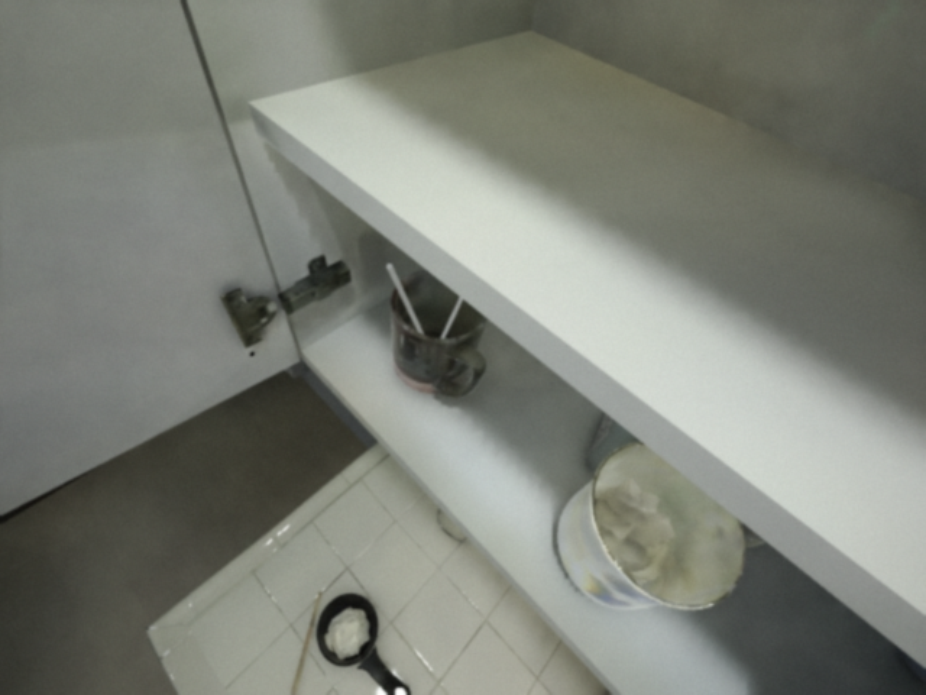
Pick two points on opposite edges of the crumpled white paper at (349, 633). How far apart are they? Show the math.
Real size ≈ 5.9 cm
Endpoints: (334, 617), (361, 645)
Size in the image = √((361 - 334)² + (645 - 617)²) = 39 px
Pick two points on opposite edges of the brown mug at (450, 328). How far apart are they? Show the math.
Real size ≈ 7.8 cm
Endpoints: (392, 332), (485, 327)
Size in the image = √((485 - 392)² + (332 - 327)²) = 93 px
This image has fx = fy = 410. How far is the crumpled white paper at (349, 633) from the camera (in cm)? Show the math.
Depth = focal length × real size / size in the image = 410 × 5.9 / 39 = 62.0 cm
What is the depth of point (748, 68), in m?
0.273
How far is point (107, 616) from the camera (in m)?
1.334
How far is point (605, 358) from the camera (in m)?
0.149
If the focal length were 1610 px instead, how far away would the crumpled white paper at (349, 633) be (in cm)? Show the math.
Depth = focal length × real size / size in the image = 1610 × 5.9 / 39 = 243.6 cm
